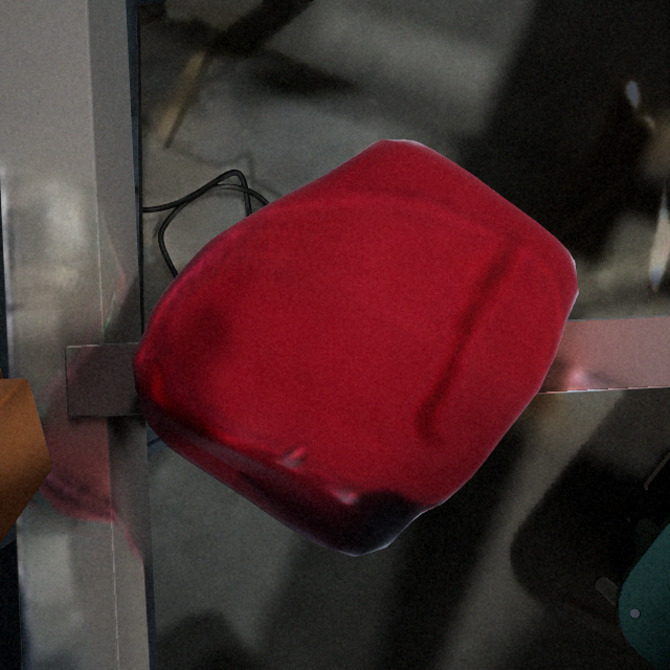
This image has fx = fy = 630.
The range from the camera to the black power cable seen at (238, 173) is 98.4 centimeters.
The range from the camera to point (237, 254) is 22.9 centimeters.
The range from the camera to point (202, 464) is 25.0 centimeters.
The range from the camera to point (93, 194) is 26.3 centimeters.
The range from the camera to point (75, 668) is 26.1 centimeters.
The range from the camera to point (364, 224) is 22.8 centimeters.
